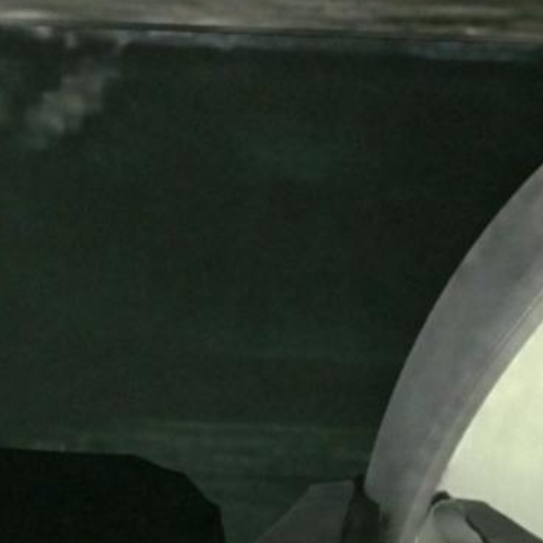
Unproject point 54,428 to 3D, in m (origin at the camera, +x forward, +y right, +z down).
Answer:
(0.170, -0.029, 0.021)

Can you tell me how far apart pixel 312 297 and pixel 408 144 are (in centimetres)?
2.4

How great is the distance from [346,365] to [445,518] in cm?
6.2

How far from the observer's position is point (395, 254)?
15.9 cm

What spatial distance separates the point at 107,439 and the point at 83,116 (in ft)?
0.145

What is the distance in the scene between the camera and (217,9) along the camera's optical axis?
0.495ft

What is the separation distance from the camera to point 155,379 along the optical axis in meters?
0.166

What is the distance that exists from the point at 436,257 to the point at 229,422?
36mm

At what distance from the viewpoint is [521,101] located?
0.151m

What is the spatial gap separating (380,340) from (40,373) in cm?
4.5

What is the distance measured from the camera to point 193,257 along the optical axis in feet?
0.527

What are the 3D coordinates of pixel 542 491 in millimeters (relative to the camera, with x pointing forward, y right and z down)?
(146, 32, 26)

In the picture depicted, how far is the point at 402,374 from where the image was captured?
0.107 meters

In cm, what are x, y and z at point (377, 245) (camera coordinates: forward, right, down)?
(15.8, 1.4, -0.3)

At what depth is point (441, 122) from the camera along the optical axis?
15.2cm

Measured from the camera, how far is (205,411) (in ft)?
0.550

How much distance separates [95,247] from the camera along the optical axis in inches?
6.34

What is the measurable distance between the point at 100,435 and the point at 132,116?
0.044 meters
